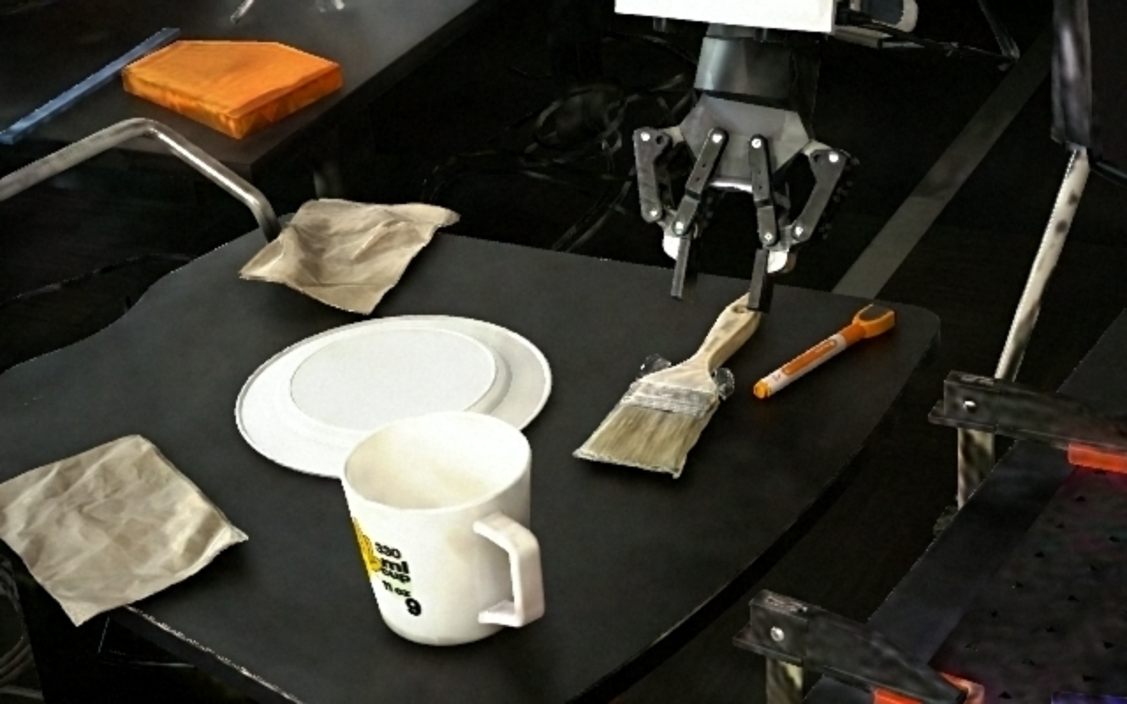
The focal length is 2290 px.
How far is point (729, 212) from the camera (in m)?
3.170
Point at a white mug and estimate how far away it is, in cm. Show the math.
Position in the image: (444, 560)
Edges: (421, 413), (484, 638)
Span in the image = √((484 - 421)² + (638 - 413)²) = 234 px
True span ≈ 12.0 cm
Distance from the camera = focal length · true span / span in the image = 2290 · 12.0 / 234 = 117.4 cm
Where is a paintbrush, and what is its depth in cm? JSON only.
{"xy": [655, 439], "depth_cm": 128.4}
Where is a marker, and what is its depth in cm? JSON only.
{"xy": [809, 359], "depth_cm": 135.3}
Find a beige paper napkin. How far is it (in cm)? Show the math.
Position in the image: (122, 493)
Edges: (24, 562), (196, 485)
Span in the image = √((196 - 24)² + (562 - 485)²) = 188 px
True span ≈ 10.5 cm
Distance from the camera = focal length · true span / span in the image = 2290 · 10.5 / 188 = 127.9 cm
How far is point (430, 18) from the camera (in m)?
2.396
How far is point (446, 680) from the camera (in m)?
1.125
